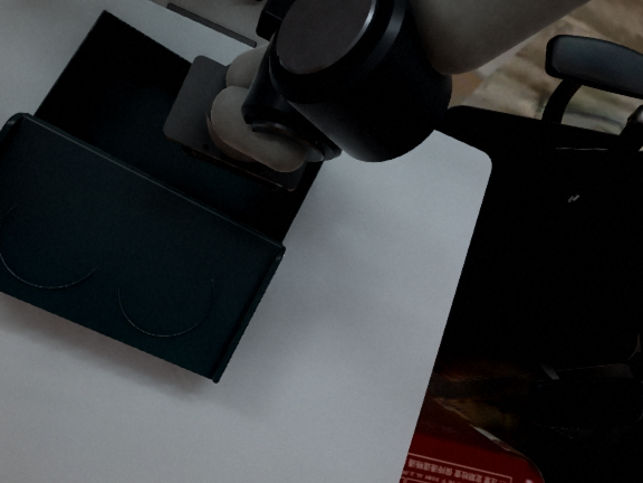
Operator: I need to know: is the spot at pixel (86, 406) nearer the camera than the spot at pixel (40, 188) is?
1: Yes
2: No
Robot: 2
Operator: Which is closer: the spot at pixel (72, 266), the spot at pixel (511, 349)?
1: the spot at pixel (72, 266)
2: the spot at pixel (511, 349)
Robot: 1
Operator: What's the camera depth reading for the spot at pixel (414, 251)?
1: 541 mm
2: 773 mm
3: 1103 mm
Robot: 1
